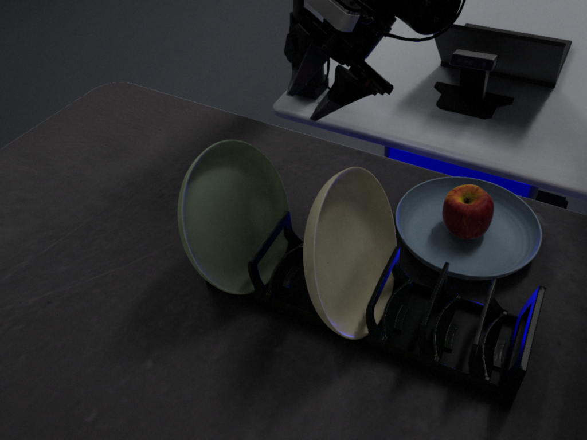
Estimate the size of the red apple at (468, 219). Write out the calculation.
Real size ≈ 7.5 cm
Endpoints: (468, 184), (468, 239)
Size in pixels = 239 − 184 = 55 px
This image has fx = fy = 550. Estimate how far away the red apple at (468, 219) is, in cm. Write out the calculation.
Depth = focal length × real size ÷ size in pixels = 550 × 7.5 ÷ 55 = 75.0 cm
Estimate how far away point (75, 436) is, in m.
0.592
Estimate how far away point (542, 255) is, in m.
0.747
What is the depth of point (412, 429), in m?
0.581
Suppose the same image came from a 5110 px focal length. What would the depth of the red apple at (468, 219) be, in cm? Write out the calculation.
Depth = focal length × real size ÷ size in pixels = 5110 × 7.5 ÷ 55 = 696.8 cm
